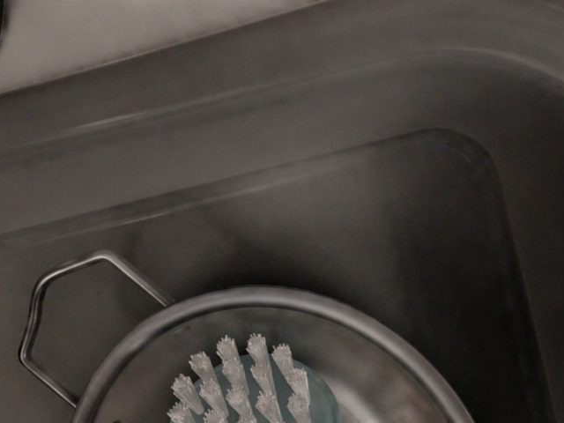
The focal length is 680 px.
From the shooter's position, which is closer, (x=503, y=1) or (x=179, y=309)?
(x=503, y=1)

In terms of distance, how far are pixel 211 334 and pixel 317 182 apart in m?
0.05

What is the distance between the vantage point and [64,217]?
0.18m

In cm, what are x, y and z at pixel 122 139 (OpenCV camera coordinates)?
(-2.7, -1.2, 11.3)

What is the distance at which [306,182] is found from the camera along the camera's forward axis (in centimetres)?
17.3

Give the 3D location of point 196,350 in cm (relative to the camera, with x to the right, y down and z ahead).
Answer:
(-2.1, 3.4, 16.9)

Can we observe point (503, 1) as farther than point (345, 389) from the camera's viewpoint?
No

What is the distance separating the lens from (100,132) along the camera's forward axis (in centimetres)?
11.1

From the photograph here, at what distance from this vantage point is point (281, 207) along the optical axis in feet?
0.57

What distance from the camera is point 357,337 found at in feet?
0.50

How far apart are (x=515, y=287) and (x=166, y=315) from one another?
80mm

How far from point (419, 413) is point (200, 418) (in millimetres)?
51

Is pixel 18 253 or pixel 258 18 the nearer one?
pixel 258 18

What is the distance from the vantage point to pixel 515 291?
0.16 metres

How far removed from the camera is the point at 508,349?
0.525 ft

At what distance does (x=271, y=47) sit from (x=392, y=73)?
0.02 m

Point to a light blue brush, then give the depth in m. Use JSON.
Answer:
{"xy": [277, 384], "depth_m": 0.162}

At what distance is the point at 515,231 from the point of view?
15.3 cm
